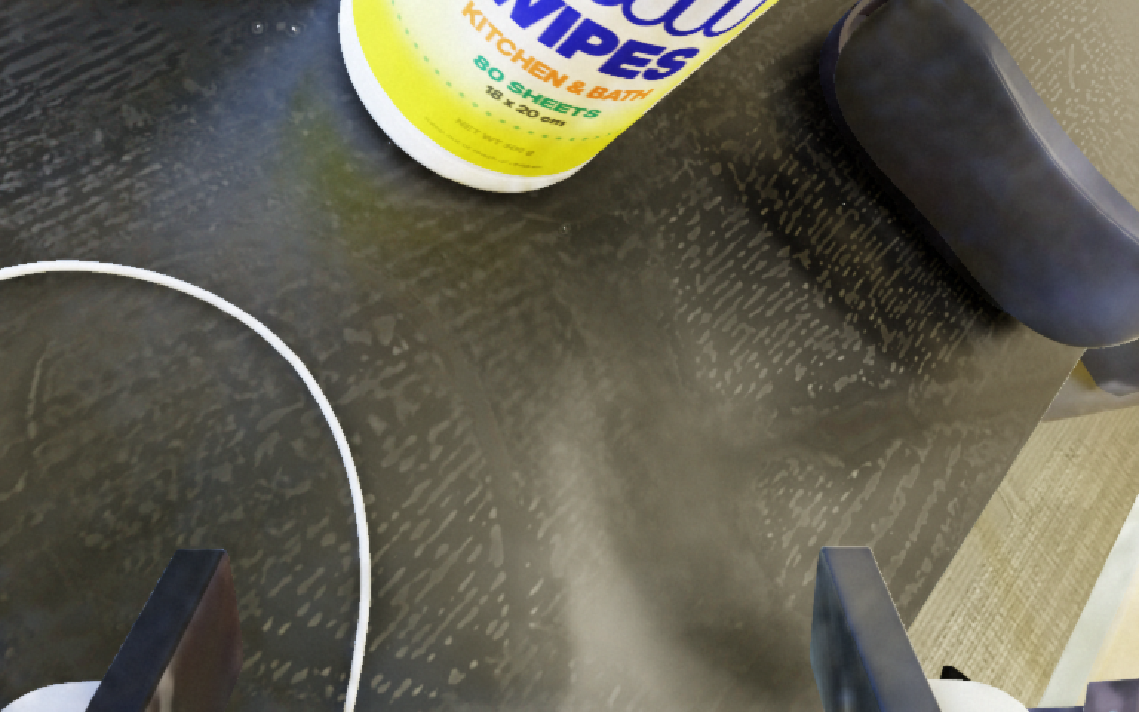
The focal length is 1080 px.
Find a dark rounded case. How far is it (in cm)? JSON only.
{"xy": [878, 67], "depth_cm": 41.9}
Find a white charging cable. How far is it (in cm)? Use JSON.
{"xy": [51, 266], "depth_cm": 30.0}
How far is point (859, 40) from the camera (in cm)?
42.1
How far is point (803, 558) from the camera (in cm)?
40.8
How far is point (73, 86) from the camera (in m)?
0.32
